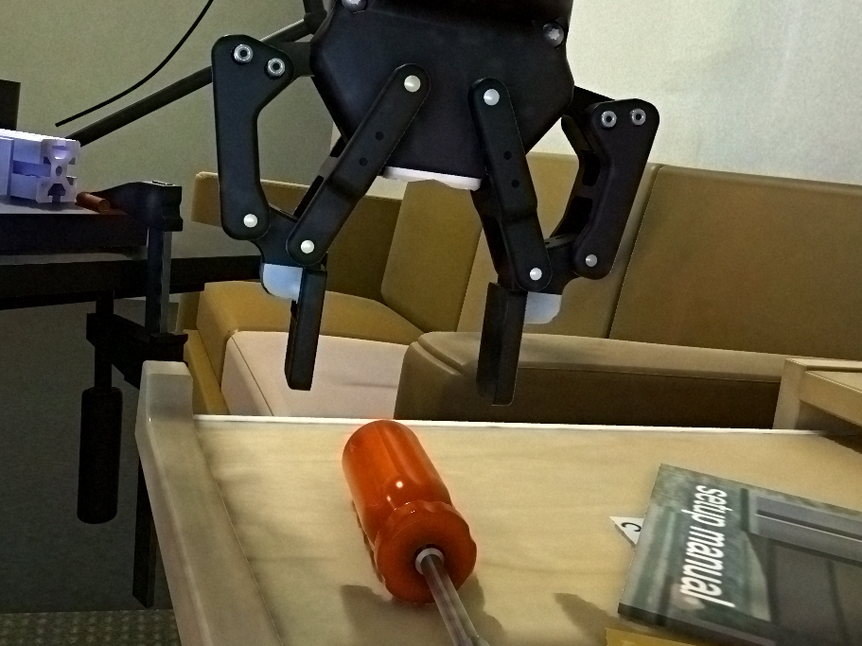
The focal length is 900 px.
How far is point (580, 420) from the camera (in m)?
0.63
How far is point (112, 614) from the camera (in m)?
1.49
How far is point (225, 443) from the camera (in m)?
0.37
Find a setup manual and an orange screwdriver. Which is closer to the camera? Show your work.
Setup manual: at (766, 572), depth: about 31.1 cm
Orange screwdriver: at (414, 571), depth: about 25.8 cm
Compare the depths: 25.8 < 31.1
Closer to the camera: orange screwdriver
